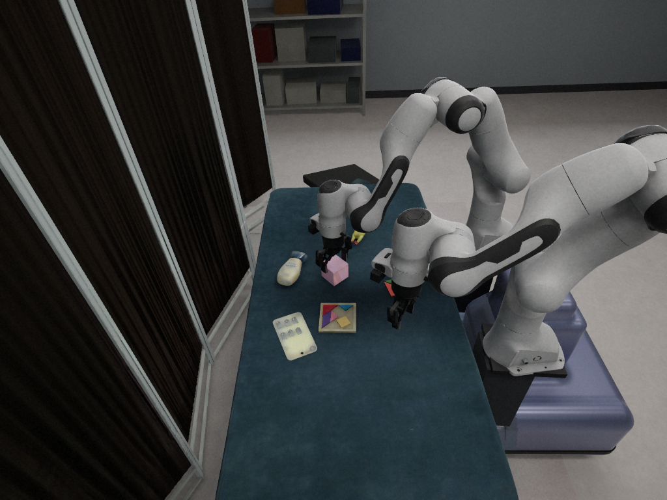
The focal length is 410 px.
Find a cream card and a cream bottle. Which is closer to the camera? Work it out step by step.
Cream card: pixel (292, 331), depth ≈ 132.2 cm
Cream bottle: pixel (284, 274), depth ≈ 146.9 cm
Compare the depths: 132.2 < 146.9
Answer: cream card
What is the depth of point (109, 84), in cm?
123.1
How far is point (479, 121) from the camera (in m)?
1.12
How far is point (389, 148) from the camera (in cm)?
116.6
